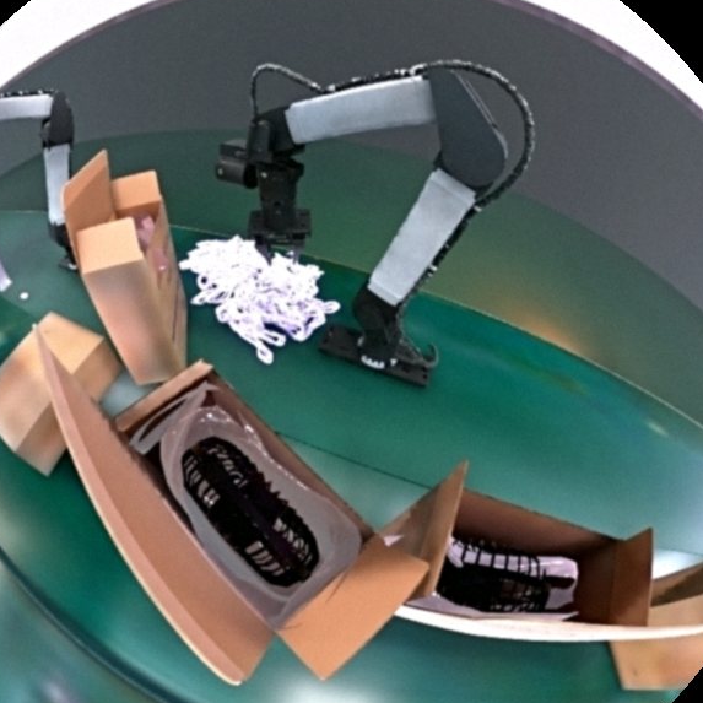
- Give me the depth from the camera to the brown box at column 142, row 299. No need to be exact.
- 36 cm
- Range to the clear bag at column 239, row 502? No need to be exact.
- 20 cm
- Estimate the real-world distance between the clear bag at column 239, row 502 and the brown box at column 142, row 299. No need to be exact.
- 30 cm
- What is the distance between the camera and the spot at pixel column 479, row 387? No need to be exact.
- 57 cm
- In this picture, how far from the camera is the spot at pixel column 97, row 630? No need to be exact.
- 21 cm
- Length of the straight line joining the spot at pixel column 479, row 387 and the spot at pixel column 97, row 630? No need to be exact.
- 72 cm
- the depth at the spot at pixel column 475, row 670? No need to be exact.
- 26 cm
